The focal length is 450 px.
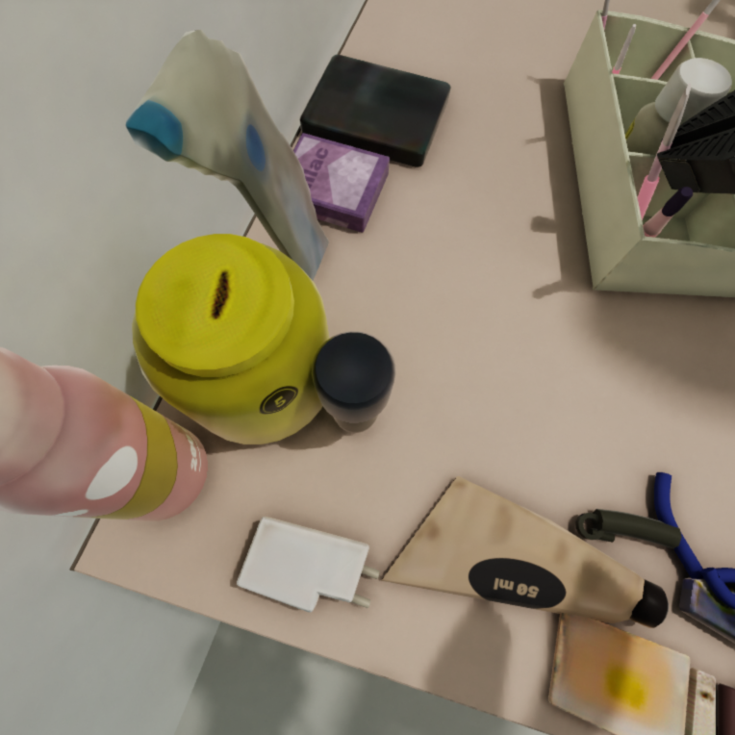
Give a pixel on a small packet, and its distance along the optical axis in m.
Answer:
(604,672), 0.250 m

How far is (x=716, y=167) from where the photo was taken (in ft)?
0.830

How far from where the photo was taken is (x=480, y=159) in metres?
0.384

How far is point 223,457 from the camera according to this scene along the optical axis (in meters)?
0.293

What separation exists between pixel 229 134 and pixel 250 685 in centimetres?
85.5

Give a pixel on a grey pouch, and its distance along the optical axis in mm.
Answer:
(184,101), 183 mm

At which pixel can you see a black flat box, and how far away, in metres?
(396, 124), 0.375 metres

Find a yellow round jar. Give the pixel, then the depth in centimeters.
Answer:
[255,384], 21.3 centimeters

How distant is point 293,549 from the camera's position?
255 millimetres

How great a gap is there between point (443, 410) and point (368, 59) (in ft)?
1.146

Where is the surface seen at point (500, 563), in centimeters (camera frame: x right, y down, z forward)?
(7.7, 11.3, 25.7)

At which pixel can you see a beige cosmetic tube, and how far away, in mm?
[500,562], 257 mm

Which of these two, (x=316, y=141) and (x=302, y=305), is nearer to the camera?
(x=302, y=305)

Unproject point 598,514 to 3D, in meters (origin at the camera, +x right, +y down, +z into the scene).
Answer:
(0.143, 0.090, 0.275)

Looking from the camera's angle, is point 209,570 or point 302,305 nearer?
point 302,305

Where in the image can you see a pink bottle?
(104,437)

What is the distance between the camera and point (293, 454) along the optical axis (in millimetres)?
294

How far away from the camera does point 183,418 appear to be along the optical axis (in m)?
0.301

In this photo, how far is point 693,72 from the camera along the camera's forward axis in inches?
11.50

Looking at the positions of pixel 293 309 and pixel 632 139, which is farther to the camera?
pixel 632 139

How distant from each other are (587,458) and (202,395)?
0.801 ft

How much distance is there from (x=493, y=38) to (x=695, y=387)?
1.233 ft

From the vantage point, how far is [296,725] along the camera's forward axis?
735mm
